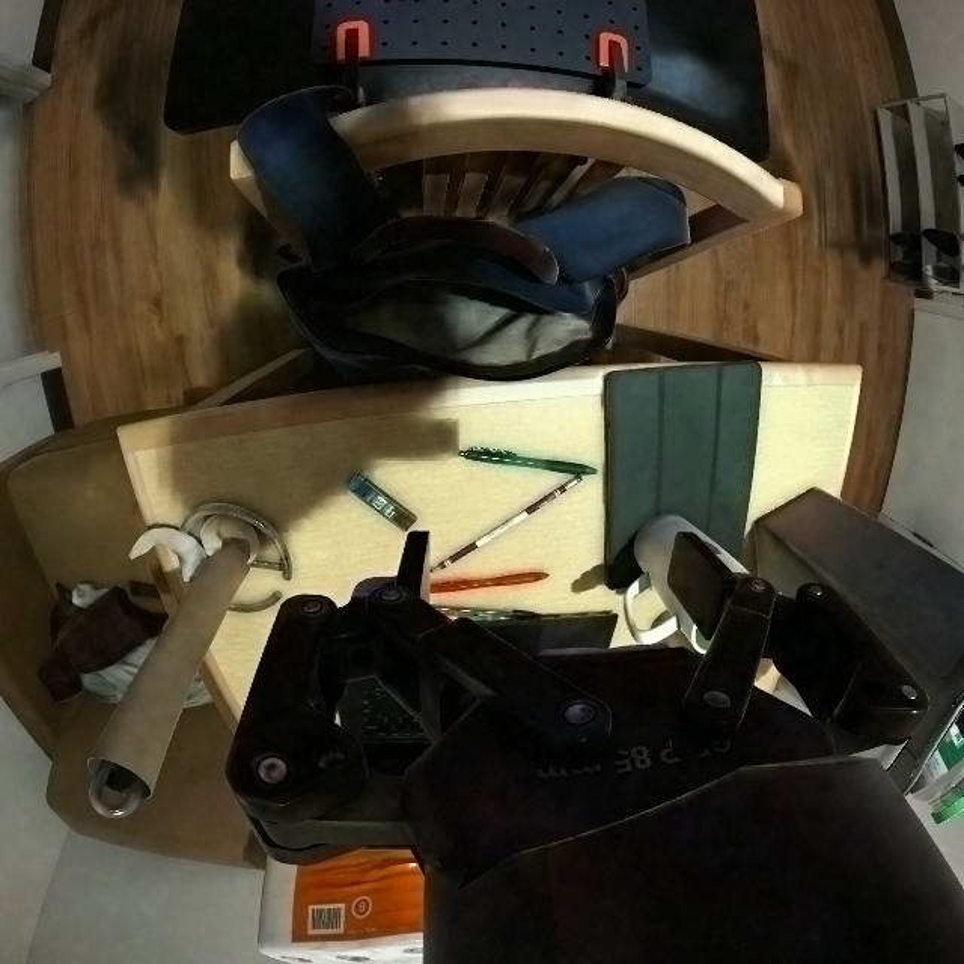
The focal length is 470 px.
<question>tool tip to the red pen at x=493, y=582, in tool frame
Tell me briefly.</question>
<answer>Move the gripper 0.6 cm to the left, 19.3 cm down and 28.5 cm forward.</answer>
<question>Would a 42 cm advance of the TCP along its approach vector fall short of the dark backpack at x=366, y=315?</question>
<answer>no</answer>
<question>Looking down the gripper's axis, how far ahead of the tips is the cardboard tube at x=136, y=716? Tell me briefly.</question>
<answer>1.1 cm along the approach axis.</answer>
<question>How much reach is still needed along the approach axis to get level with the metal paper towel holder at x=274, y=567? Tell me briefly.</question>
<answer>25.7 cm ahead.</answer>
<question>How far left or right of the fingertips is the chair at x=564, y=113? Tell me briefly.</question>
<answer>3.7 cm to the right.</answer>
<question>In the wrist camera image, what side-to-side and up-down translation aligns the tool tip with the dark backpack at x=366, y=315? Tell me briefly.</question>
<answer>It needs 11.2 cm to the left and 8.4 cm up.</answer>
<question>Where does the dark green slab at x=710, y=437 sit, left or right, with respect to the gripper? Tell me briefly.</question>
<answer>Confirmed: right.</answer>
